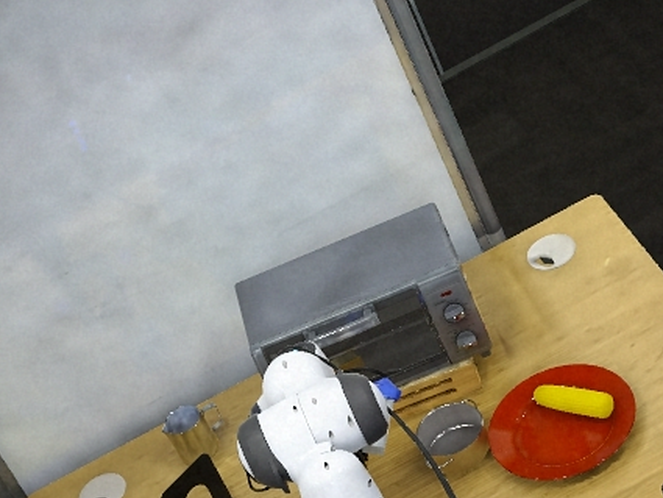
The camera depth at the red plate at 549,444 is 3.83 m.
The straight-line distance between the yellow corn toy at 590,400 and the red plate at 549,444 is 0.10 m.
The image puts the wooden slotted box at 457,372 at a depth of 3.95 m.
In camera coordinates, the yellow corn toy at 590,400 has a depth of 3.81 m.
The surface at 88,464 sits 4.20 m from the camera.
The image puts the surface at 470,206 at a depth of 4.25 m.
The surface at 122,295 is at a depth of 4.09 m.
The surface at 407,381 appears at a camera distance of 3.95 m.
